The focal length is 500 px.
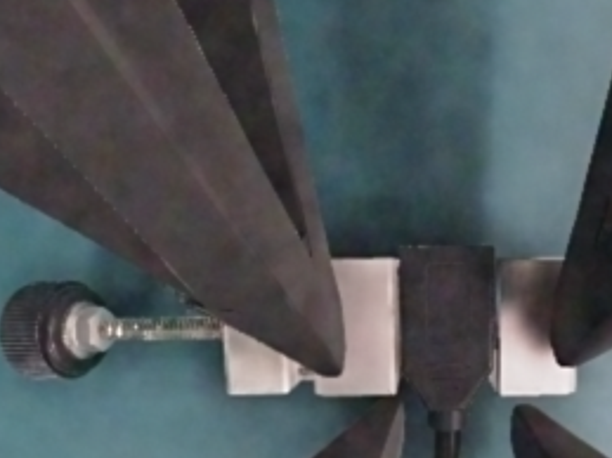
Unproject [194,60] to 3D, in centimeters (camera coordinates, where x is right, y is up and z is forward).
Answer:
(-0.7, 1.3, 4.7)

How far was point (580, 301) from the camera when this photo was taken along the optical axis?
0.218 feet

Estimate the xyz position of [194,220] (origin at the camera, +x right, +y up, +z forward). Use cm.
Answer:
(-0.9, 0.0, 5.0)

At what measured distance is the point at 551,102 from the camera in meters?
0.102

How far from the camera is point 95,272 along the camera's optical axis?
4.92 inches

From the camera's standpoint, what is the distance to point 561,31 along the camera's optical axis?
0.102m

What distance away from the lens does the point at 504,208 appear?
0.103m

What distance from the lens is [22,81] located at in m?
0.039

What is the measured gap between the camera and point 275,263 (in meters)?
0.058

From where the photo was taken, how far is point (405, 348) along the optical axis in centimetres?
8.7

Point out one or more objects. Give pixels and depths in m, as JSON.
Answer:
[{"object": "black connector", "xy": [435, 293], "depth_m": 0.086}]
